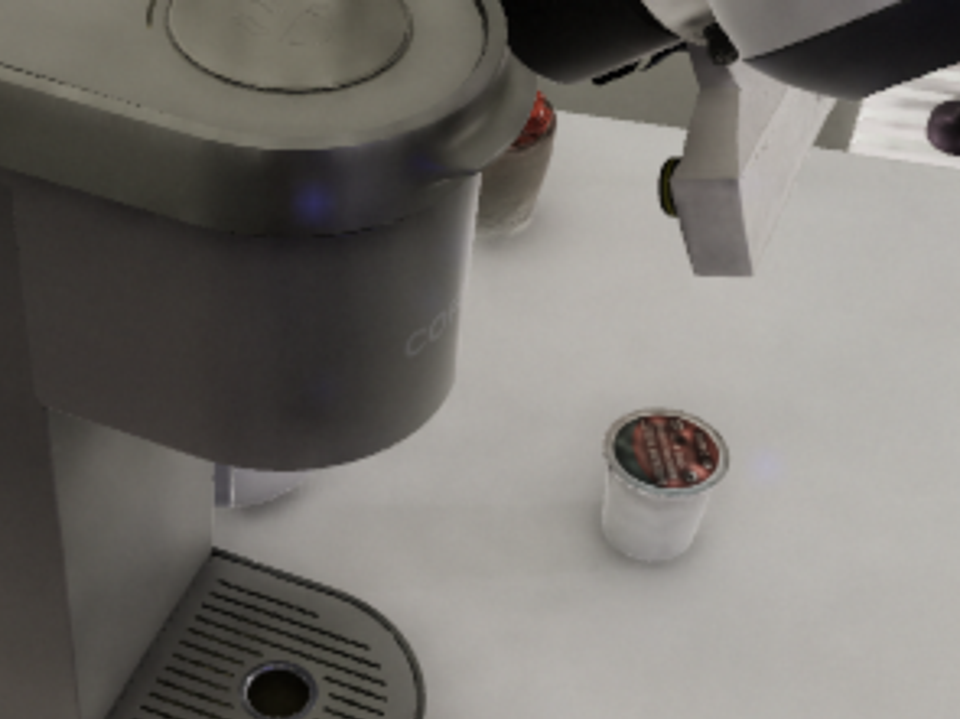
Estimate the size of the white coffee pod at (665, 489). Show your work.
Physical size ≈ 6.1 cm
Edge pixels: (665, 407), (665, 558)
Size in pixels = 558 - 407 = 151 px
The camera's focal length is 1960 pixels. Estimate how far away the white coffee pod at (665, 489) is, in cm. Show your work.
Depth = focal length * physical size / size in pixels = 1960 * 6.1 / 151 = 79.2 cm
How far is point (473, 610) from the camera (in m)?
0.771
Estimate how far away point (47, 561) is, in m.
0.606
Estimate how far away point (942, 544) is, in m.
0.811
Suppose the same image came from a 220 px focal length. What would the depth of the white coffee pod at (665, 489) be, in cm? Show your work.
Depth = focal length * physical size / size in pixels = 220 * 6.1 / 151 = 8.9 cm
